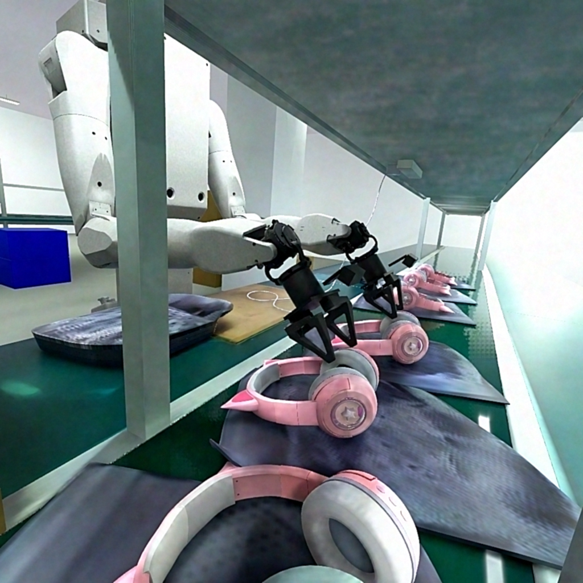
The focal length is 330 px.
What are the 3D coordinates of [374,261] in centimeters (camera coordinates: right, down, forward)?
(19.9, -7.2, 78.4)

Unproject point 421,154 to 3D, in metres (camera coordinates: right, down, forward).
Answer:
(0.411, -0.432, 1.030)

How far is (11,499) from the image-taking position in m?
0.321

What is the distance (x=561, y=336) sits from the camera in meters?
0.985

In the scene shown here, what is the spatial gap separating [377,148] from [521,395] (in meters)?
0.760

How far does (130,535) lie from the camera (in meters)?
0.289

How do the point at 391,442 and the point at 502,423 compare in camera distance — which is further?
the point at 502,423

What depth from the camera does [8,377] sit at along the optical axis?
535 millimetres

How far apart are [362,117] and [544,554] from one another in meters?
0.746

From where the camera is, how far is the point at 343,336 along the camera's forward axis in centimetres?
59.2

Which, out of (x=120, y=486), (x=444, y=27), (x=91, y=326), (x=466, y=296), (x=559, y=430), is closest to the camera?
(x=120, y=486)

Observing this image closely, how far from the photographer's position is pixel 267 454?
383 millimetres

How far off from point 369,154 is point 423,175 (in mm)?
503

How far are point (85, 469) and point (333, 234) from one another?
64.8cm

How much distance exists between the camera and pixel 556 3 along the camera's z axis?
316mm

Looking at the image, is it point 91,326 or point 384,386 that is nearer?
point 384,386

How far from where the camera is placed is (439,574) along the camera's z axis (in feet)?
0.931
